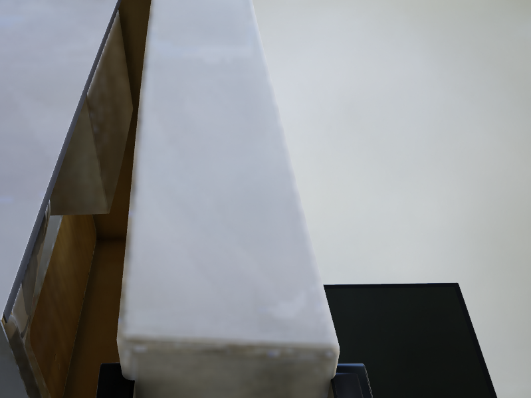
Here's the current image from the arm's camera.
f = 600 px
<question>How far is the brown flat panel near (52,352) laterally from where the fingertips are? Tell me briefly.</question>
<answer>Estimate: 10.9 cm to the left.</answer>
<question>How far is the brown flat panel near (52,352) beyond where the jaws currently end, along the gripper axis? Tell me briefly.</question>
<answer>Approx. 20.6 cm.</answer>
